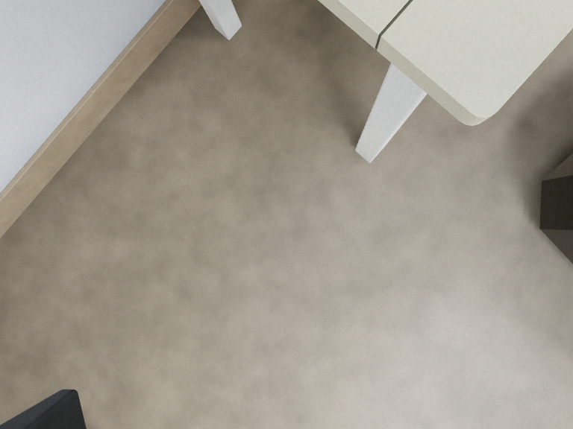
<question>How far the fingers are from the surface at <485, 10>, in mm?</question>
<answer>That's about 265 millimeters.</answer>
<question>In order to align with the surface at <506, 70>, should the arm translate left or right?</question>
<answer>Easy: right.</answer>
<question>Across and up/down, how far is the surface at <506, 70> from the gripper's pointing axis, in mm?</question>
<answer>It's 100 millimeters to the right and 33 millimeters up in the gripper's frame.</answer>
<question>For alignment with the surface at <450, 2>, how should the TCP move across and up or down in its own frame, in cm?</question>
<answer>Aligning the claw with the surface at <450, 2> in the tool frame takes 6.9 centimeters to the right and 6.7 centimeters up.</answer>
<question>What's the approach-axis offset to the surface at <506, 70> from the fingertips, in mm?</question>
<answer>Still 228 millimeters.</answer>
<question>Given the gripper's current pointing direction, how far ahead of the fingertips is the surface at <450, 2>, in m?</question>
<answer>0.244 meters ahead.</answer>
